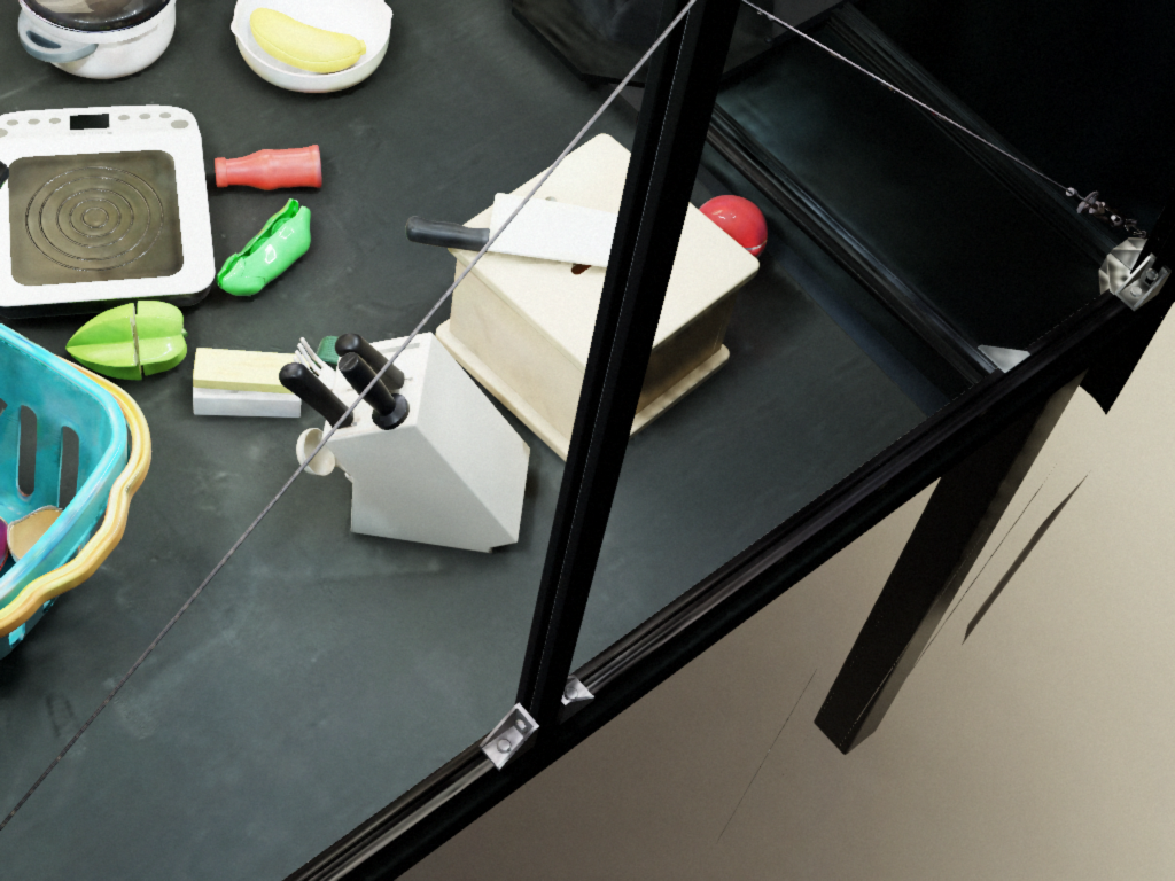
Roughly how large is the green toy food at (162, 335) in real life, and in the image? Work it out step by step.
Actual size ≈ 4.6 cm
Opposite edges: (159, 301), (166, 370)
Size in the image = sqrt((166 - 159)^2 + (370 - 301)^2) = 69 px
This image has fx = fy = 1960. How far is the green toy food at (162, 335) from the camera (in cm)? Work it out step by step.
Depth = focal length * actual size / size in the image = 1960 * 4.6 / 69 = 130.7 cm
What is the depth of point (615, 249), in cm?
81.2
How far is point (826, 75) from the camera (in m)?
1.556
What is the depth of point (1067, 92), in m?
1.435
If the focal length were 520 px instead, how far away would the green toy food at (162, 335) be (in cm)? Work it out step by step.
Depth = focal length * actual size / size in the image = 520 * 4.6 / 69 = 34.7 cm
